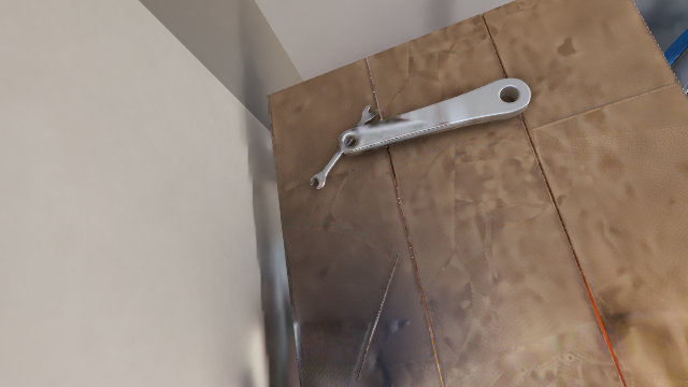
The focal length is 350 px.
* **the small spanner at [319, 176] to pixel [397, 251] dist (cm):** 12.0
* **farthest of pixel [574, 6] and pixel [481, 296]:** pixel [574, 6]
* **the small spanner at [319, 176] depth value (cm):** 39.6
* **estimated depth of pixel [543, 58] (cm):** 37.5
